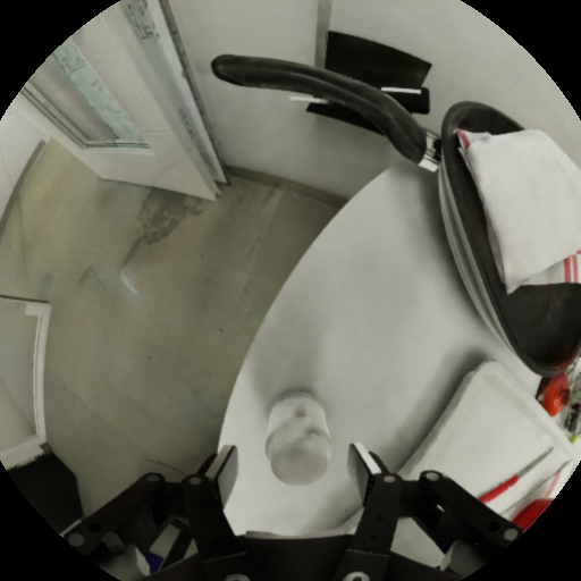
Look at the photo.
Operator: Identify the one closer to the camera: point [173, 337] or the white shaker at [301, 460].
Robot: The white shaker at [301, 460].
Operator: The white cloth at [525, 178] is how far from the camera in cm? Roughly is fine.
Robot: ~12 centimetres.
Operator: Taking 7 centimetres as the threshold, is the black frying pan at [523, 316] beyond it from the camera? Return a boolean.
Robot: True
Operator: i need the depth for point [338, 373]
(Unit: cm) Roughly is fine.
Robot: ~17 centimetres.
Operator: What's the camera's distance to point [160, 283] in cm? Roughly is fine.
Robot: ~91 centimetres.
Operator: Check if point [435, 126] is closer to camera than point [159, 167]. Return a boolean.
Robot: True
